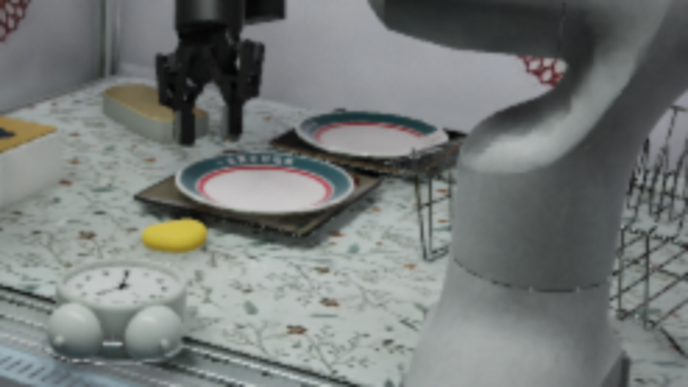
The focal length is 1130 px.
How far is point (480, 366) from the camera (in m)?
0.701
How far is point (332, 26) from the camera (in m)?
1.673
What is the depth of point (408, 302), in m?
1.043
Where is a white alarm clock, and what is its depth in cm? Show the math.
Pixel: (135, 324)
Edges: (55, 311), (186, 311)
Apparent size = 186 - 55 = 131 px
True size ≈ 10.4 cm
Distance from the camera = focal length · true size / apparent size = 1130 · 10.4 / 131 = 89.7 cm
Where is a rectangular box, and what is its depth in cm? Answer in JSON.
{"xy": [4, 190], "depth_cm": 119.0}
